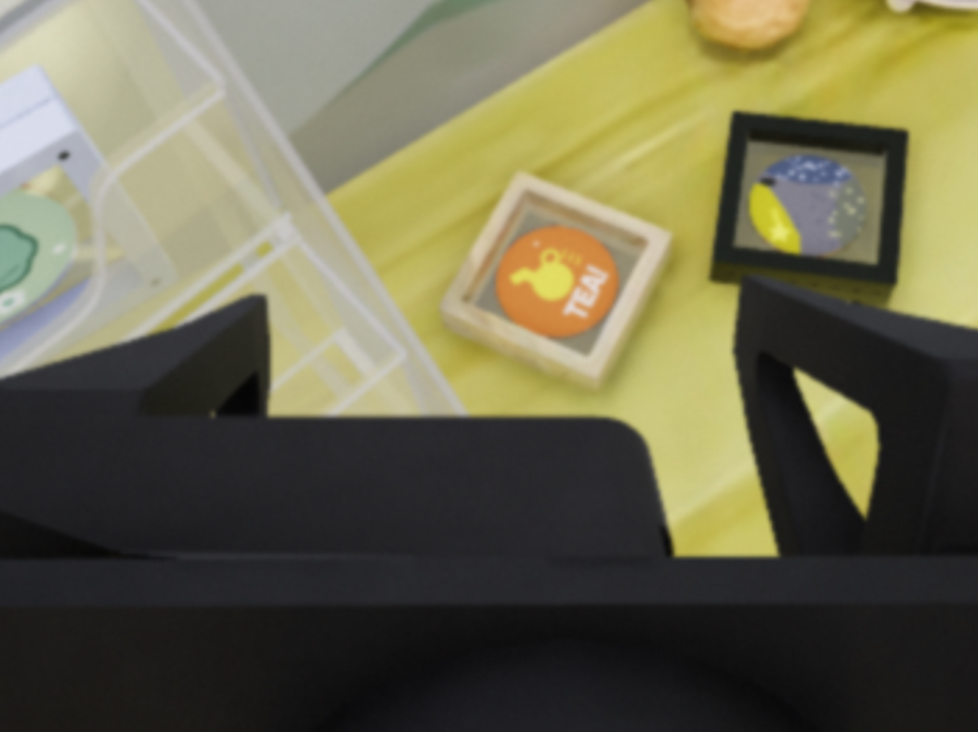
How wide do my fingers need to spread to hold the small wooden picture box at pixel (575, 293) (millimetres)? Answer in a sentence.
The real width of the small wooden picture box at pixel (575, 293) is roughly 69 millimetres.
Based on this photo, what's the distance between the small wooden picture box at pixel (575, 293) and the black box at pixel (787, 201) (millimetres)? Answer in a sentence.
The small wooden picture box at pixel (575, 293) and the black box at pixel (787, 201) sit about 90 millimetres from each other.
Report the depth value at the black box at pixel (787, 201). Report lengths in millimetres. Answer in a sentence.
From where the picture was taken, the black box at pixel (787, 201) is about 516 millimetres away.
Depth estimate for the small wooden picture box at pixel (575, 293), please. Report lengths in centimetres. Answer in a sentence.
Seen from the camera, the small wooden picture box at pixel (575, 293) lies at a depth of 51.0 centimetres.
